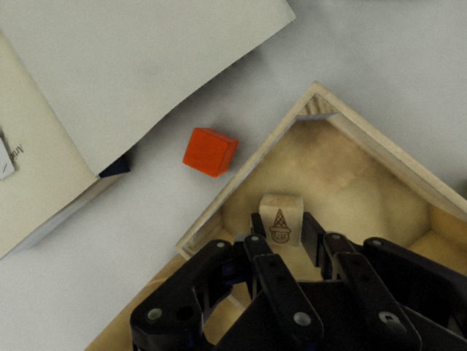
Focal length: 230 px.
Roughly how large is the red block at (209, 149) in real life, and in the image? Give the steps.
True span: about 3.5 cm
Edges: (201, 171), (217, 131)
Span in pixels = sqrt((217 - 201)^2 + (171 - 131)^2) = 43 px
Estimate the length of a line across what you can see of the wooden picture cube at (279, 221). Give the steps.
True span: about 3.8 cm
Edges: (278, 244), (282, 195)
Span in pixels = sqrt((282 - 278)^2 + (244 - 195)^2) = 49 px
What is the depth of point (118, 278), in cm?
24.9
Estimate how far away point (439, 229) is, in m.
0.151
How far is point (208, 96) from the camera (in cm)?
18.9
